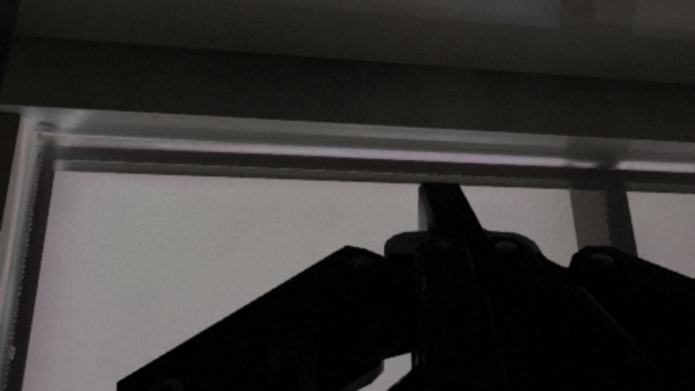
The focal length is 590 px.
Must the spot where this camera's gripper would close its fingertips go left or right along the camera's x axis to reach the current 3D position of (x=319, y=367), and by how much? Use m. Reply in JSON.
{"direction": "left", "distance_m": 0.032}

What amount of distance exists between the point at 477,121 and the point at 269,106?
0.974 feet

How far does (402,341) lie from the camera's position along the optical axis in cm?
12.4

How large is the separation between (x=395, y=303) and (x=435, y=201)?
0.042 meters

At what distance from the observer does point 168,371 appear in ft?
0.294

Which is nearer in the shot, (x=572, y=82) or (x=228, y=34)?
(x=228, y=34)

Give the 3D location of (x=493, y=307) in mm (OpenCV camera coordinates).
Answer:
(31, 24, 127)

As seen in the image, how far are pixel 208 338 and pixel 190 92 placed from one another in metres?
0.734

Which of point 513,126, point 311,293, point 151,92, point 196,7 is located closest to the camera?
point 311,293

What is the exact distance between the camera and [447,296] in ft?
0.332

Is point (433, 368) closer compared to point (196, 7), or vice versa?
point (433, 368)

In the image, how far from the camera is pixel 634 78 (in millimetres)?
912

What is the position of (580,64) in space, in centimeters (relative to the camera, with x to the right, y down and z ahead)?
(34.5, -19.4, 87.1)

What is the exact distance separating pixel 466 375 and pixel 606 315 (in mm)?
29

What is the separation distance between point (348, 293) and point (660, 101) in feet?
3.120

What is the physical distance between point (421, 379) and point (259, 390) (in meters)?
0.026

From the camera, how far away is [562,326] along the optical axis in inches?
3.70

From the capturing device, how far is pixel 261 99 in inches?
31.59

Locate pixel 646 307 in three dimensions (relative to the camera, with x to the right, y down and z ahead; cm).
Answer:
(5.7, 2.1, 11.2)

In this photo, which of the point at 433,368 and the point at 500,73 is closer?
the point at 433,368

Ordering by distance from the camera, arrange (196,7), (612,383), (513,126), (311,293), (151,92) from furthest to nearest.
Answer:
(513,126) > (151,92) > (196,7) > (311,293) > (612,383)

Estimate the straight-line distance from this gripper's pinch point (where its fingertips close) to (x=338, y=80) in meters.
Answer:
0.681

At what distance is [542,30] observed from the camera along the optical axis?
787 millimetres

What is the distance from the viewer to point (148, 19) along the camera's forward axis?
74.8 cm

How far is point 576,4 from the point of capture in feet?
2.412

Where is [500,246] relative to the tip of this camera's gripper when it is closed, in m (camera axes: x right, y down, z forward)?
(0.007, 0.006, -0.047)

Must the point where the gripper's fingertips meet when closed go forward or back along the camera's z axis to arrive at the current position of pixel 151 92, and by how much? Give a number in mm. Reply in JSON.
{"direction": "forward", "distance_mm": 607}
